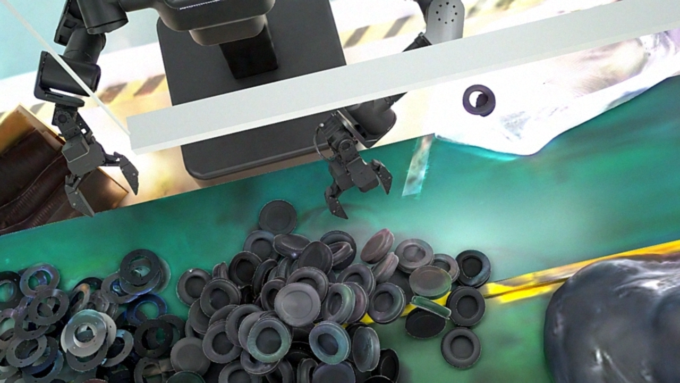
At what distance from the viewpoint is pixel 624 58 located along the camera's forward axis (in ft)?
7.388

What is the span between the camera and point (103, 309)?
1.860 metres

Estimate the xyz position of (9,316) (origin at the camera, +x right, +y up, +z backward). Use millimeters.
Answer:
(-802, -304, -1904)

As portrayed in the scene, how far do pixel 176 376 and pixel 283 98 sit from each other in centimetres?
95.1

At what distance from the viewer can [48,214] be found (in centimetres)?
258.8

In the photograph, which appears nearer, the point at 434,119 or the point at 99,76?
the point at 99,76

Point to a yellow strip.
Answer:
[529,281]

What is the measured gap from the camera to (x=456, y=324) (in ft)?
6.113

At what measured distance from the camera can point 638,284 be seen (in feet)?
5.599

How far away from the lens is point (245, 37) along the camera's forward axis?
189.5 cm

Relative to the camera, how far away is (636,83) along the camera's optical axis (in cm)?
196.8

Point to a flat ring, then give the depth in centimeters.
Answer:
(162, 287), 192.1 centimeters

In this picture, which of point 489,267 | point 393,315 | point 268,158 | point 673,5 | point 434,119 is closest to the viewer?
point 673,5

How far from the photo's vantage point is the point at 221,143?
2.465 m

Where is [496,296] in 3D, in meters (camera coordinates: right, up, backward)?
(0.375, -0.251, -1.875)

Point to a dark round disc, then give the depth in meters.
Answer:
(283,212), 1.936 meters

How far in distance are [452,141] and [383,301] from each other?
0.471 m

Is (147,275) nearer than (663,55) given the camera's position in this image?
Yes

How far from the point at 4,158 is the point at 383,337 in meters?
1.516

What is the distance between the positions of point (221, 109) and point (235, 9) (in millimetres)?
660
